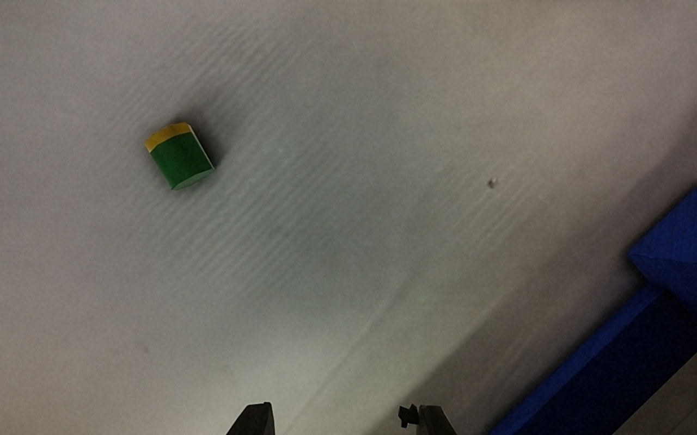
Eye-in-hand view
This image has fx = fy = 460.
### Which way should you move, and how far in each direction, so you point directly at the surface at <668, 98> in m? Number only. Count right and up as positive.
(0.136, 0.038)

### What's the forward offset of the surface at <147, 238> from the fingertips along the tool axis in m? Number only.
0.084

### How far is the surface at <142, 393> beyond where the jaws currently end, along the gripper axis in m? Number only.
0.057

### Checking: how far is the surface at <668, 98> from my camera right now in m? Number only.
0.191

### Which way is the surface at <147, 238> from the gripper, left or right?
left

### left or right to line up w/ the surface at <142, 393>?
left

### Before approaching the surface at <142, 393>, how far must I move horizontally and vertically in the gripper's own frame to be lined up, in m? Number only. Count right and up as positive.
(-0.075, -0.056)

